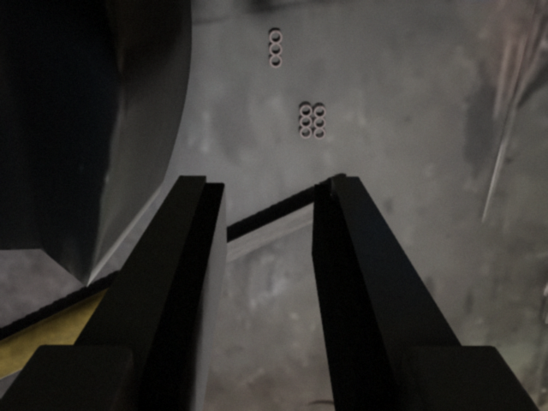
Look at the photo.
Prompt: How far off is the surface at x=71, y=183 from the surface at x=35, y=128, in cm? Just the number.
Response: 2.0

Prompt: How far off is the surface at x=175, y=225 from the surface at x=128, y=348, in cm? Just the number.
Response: 2.9

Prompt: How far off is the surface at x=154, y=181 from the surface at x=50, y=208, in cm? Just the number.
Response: 3.0

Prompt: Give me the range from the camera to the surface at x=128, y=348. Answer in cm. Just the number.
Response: 3.7

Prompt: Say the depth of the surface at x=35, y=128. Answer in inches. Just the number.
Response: 5.2

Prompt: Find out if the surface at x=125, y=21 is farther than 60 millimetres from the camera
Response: yes

